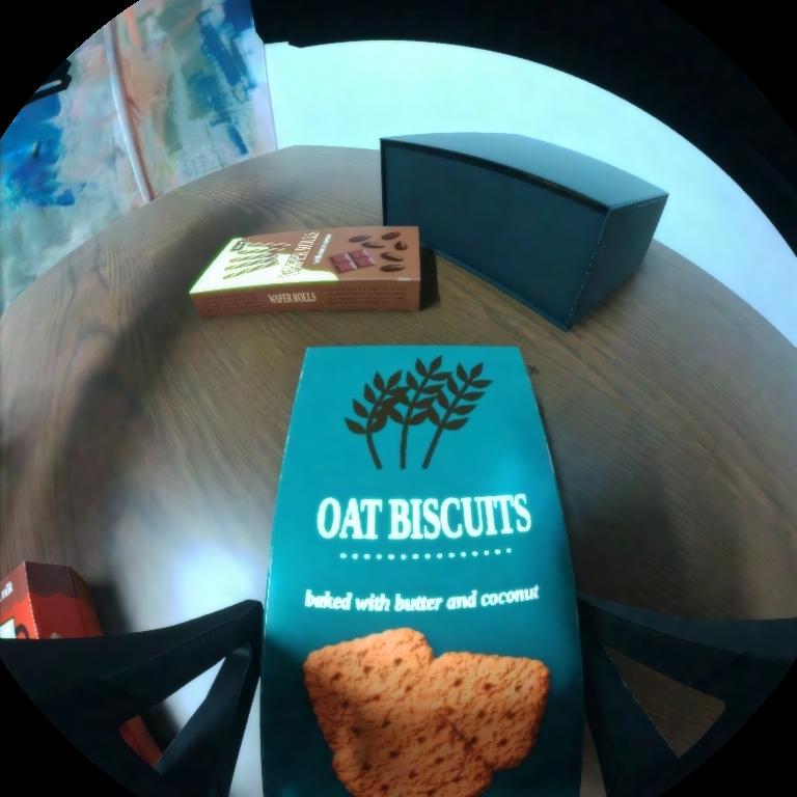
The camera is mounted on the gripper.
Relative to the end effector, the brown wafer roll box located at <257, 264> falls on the left.
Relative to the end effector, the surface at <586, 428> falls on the right.
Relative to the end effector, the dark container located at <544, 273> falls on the right.
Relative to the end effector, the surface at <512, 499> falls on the right.
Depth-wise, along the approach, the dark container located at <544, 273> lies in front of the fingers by 0.11 metres.
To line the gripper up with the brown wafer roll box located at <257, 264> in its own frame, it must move 0.14 metres up.
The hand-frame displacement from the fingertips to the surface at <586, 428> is 0.08 metres right, 0.04 metres up and 0.07 metres forward.
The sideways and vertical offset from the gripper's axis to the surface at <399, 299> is 0.01 metres left and 0.11 metres up.
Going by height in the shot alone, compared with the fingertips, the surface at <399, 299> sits higher.
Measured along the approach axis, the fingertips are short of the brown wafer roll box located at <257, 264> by 0.12 metres.
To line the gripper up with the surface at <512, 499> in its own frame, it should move 0.02 metres right and 0.04 metres up.
